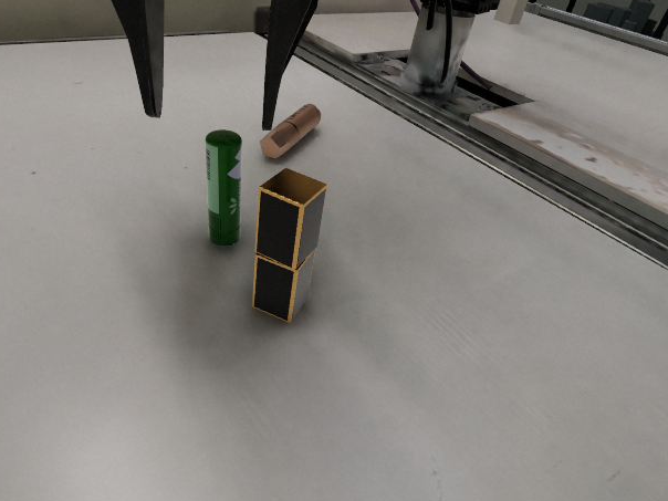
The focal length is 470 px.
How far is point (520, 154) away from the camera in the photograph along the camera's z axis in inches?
18.78

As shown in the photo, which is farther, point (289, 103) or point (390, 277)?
point (289, 103)

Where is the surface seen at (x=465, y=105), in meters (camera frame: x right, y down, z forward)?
(0.155, -0.171, 0.551)

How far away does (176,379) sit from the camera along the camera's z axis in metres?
0.21

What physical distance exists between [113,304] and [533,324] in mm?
229

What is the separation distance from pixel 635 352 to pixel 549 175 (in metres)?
0.24

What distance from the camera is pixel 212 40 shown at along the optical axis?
593 mm

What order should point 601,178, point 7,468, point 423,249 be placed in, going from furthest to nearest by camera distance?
point 601,178 → point 423,249 → point 7,468

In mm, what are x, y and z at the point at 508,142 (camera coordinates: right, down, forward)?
(180, -112, 483)

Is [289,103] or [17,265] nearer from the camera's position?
[17,265]

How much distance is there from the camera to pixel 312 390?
213 millimetres

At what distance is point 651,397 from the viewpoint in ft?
0.79

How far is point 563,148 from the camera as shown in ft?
1.54

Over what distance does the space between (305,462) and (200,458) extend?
0.04 m

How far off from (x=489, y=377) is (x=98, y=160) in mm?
297

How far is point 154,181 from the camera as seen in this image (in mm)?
324

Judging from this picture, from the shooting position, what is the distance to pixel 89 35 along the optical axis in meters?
0.58
